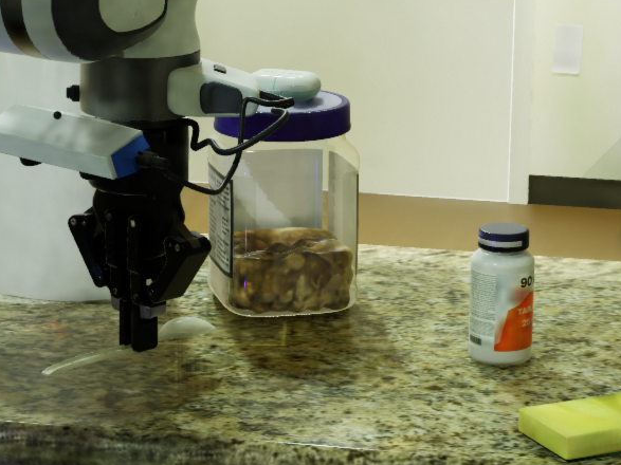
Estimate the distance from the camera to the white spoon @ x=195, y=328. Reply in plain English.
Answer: Roughly 6.1 feet.
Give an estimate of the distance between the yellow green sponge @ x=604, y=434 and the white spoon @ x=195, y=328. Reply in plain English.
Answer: About 1.1 feet apart.
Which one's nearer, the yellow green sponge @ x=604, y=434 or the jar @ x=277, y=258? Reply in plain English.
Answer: Going with the yellow green sponge.
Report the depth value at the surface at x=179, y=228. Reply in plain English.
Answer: Estimated at 5.8 feet.
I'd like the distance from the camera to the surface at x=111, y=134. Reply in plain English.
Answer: It's roughly 5.5 feet from the lens.
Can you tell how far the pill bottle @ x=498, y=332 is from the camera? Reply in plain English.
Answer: Roughly 6.2 feet from the viewpoint.
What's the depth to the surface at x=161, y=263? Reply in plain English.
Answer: 5.9 feet, roughly.
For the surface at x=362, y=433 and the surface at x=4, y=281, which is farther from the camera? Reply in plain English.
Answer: Looks like the surface at x=4, y=281.
